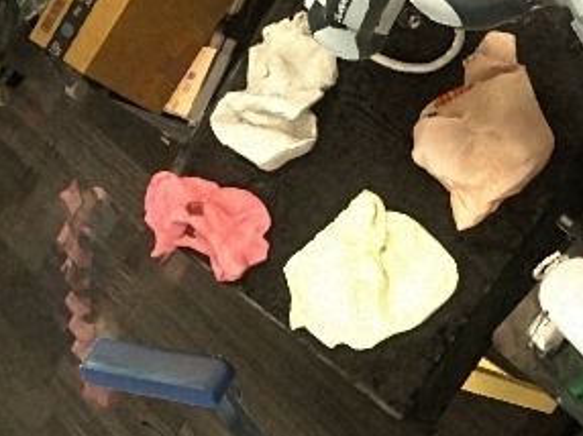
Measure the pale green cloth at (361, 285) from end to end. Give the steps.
Real size ≈ 22.6 cm
Edge pixels: (311, 332), (423, 228)
Size in pixels = √((423 - 311)² + (332 - 228)²) = 153 px
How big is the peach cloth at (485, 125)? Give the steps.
Real size ≈ 17.7 cm
Edge pixels: (428, 171), (532, 89)
Size in pixels = √((532 - 428)² + (171 - 89)²) = 132 px
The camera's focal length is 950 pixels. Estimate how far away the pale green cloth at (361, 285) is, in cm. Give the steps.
Distance from the camera = focal length · real size / size in pixels = 950 · 22.6 / 153 = 140.3 cm
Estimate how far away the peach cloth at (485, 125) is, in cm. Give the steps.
Distance from the camera = focal length · real size / size in pixels = 950 · 17.7 / 132 = 127.4 cm
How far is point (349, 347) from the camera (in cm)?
142.9
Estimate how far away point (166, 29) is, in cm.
200.5
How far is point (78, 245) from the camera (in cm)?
296.3
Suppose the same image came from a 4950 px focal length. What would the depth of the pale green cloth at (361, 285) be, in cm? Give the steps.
Distance from the camera = focal length · real size / size in pixels = 4950 · 22.6 / 153 = 731.2 cm
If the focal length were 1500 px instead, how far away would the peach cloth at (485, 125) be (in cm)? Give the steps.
Distance from the camera = focal length · real size / size in pixels = 1500 · 17.7 / 132 = 201.1 cm
